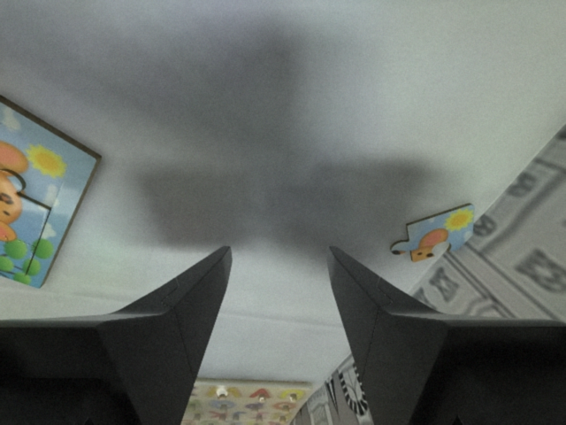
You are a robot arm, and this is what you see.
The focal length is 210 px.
* **the point at (x=183, y=287) vs the point at (x=202, y=374) closest:** point at (x=183, y=287)
* **deeper object, the point at (x=315, y=259) vs the point at (x=280, y=62):** point at (x=315, y=259)
* **camera proximity the point at (x=8, y=312) vs the point at (x=6, y=204):** point at (x=6, y=204)
* **the point at (x=189, y=296) camera range (metres):** 0.072
* **the point at (x=8, y=312) / the point at (x=280, y=62) distance (metres):** 0.315
